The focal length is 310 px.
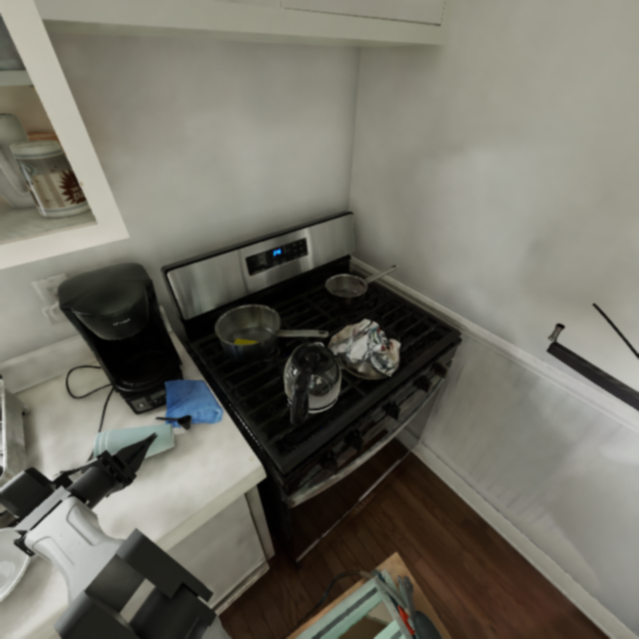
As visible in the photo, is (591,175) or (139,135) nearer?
(591,175)

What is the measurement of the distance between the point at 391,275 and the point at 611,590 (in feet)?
4.533

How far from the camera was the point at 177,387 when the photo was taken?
86.5cm

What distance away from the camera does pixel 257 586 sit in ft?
4.160

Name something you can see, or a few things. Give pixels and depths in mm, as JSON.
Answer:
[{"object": "blue cloth", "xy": [209, 411], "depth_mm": 845}, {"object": "stove", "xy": [334, 425], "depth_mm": 780}, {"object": "glass coffee pot", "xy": [308, 372], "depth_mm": 728}, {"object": "black coffee maker", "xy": [146, 349], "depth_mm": 953}, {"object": "silver saucepan", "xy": [351, 286], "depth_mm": 1213}, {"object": "multicoloured cloth", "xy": [363, 343], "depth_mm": 894}]

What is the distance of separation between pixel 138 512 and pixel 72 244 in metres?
0.556

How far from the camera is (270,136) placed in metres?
1.005

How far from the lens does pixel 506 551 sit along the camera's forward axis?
137.2cm

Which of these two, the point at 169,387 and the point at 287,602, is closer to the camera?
the point at 169,387

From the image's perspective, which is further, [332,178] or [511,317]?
[332,178]

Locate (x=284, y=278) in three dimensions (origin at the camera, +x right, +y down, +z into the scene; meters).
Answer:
(-0.131, -0.154, 1.146)

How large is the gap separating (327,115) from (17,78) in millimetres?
885

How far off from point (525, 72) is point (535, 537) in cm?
163.3

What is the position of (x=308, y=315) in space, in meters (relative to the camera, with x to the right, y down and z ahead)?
(-0.046, -0.018, 1.237)

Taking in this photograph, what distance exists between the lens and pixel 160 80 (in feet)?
2.508

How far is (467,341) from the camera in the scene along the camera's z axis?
1162 mm

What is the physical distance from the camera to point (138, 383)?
0.849 metres

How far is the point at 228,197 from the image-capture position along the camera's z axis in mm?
1019
